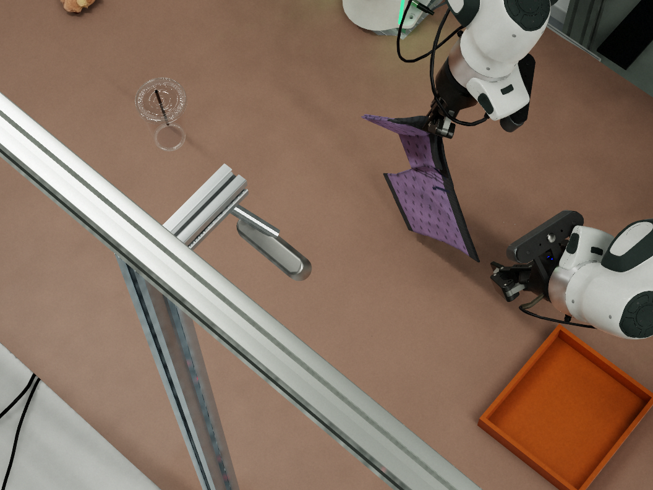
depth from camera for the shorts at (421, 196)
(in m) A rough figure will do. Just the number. 2.3
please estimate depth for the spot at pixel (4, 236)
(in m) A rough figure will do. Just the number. 2.5
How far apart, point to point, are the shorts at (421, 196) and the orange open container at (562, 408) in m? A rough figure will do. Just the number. 0.5
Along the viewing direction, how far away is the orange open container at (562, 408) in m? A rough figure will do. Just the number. 2.3
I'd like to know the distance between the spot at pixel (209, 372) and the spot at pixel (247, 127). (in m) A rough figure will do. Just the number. 0.5
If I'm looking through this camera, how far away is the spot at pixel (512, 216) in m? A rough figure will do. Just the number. 2.5
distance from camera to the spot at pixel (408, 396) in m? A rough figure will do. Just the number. 2.3
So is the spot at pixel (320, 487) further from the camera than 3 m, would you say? No.
